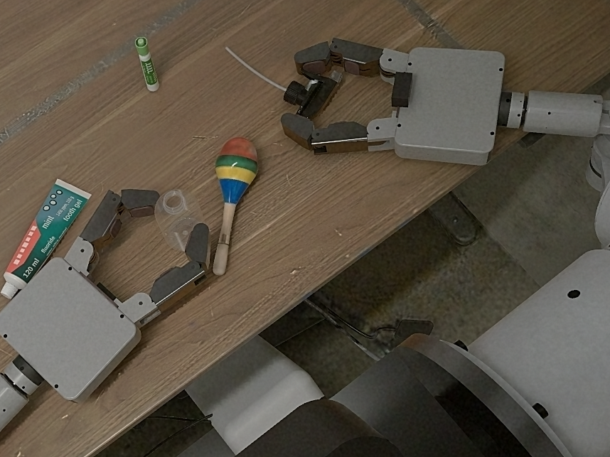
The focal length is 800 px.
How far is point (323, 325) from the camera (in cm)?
195.4
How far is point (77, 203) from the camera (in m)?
1.158
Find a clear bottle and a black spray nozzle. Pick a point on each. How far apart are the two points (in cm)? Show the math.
Clear bottle: pixel (174, 202), depth ≈ 109.5 cm
Black spray nozzle: pixel (320, 87), depth ≈ 114.9 cm
Offset across the image ≈ 26.9 cm
Depth offset = 114.9 - 109.5 = 5.4 cm
Straight-line distance = √(offset across the image² + depth offset²) = √(26.9² + 5.4²) = 27.4 cm
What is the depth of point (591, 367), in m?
0.505
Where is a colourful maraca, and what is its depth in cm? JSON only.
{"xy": [238, 153], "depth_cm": 109.8}
